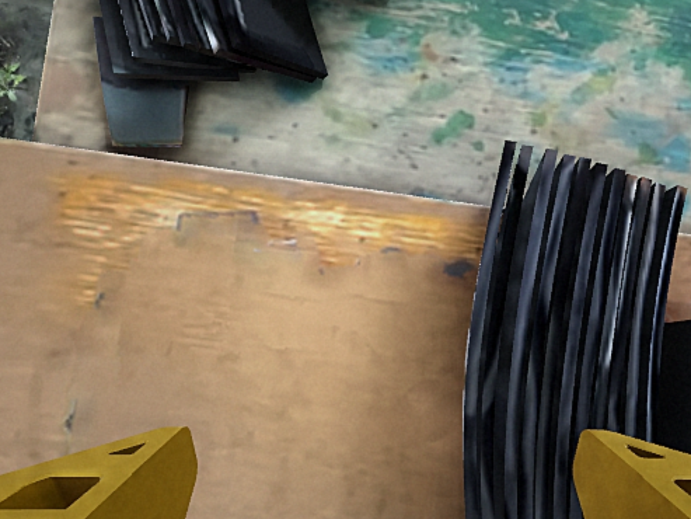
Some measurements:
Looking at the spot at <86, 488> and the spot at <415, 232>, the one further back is the spot at <415, 232>.
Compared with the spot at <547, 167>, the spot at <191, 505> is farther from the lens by 1.1 in.
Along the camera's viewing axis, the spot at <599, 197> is 5.1 in out.
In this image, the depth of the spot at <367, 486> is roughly 6.2 in.
